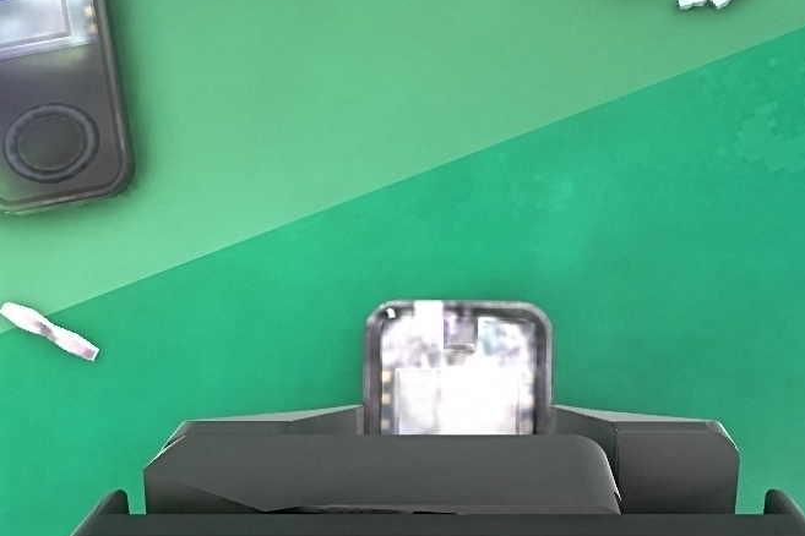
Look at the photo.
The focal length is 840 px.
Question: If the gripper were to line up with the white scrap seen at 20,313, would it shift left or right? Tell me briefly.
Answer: Left, I think.

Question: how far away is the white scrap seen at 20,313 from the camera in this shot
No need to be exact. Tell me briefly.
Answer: Estimated at 0.26 meters.

